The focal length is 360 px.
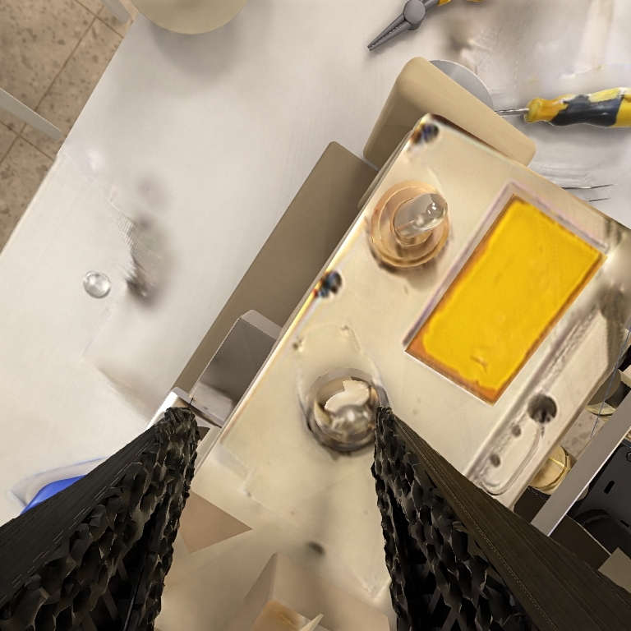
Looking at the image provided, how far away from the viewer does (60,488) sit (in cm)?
33.7

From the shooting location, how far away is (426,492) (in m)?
0.063

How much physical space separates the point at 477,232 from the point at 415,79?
0.136 metres

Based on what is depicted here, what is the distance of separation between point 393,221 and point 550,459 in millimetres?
120

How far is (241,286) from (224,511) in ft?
0.744

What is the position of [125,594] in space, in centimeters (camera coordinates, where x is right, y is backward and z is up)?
(-3.7, -6.9, -5.4)

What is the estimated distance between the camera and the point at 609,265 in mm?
116

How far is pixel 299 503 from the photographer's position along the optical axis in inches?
4.77

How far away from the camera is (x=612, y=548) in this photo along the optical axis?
318 mm

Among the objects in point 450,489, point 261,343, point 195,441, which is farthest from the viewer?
point 261,343

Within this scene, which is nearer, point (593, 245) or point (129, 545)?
point (129, 545)

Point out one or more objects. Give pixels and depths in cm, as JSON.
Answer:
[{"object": "yellow handled pliers", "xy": [409, 18], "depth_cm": 30.2}]

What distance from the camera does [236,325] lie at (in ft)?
0.826

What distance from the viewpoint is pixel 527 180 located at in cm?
11.3

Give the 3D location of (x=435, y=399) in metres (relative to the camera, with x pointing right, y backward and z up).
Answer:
(0.040, -0.119, -0.028)

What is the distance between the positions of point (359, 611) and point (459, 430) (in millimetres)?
70

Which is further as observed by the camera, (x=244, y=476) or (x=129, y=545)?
(x=244, y=476)

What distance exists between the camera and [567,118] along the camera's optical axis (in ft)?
1.014
